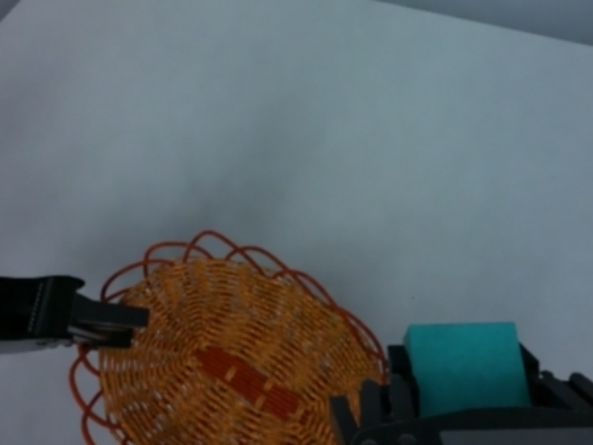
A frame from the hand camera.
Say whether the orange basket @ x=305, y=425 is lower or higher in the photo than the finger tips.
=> The orange basket @ x=305, y=425 is lower in the photo.
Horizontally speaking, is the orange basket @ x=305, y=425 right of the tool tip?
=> nope
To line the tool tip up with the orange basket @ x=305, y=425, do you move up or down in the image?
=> Move the hand down.
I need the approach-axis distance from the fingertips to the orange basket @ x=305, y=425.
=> 5.7 cm.
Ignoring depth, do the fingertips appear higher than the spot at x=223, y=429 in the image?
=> Yep.
